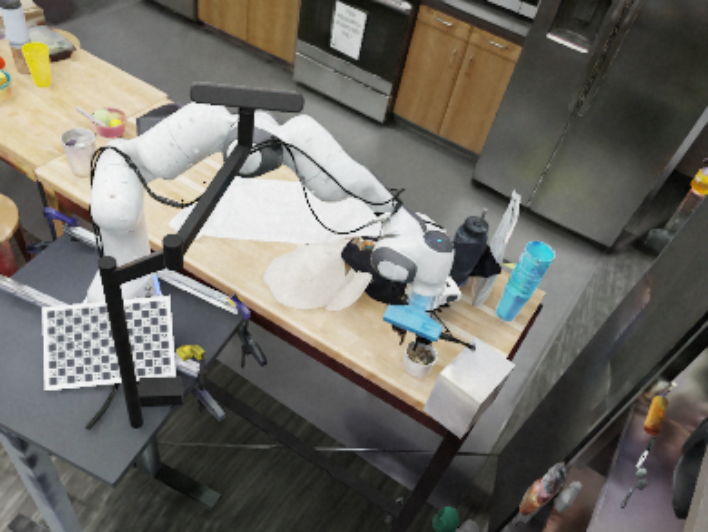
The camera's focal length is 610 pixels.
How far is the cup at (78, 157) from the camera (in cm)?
184.3
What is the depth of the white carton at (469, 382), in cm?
147.5
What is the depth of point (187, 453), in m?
2.475
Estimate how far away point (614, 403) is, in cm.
162.3
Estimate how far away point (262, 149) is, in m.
1.180
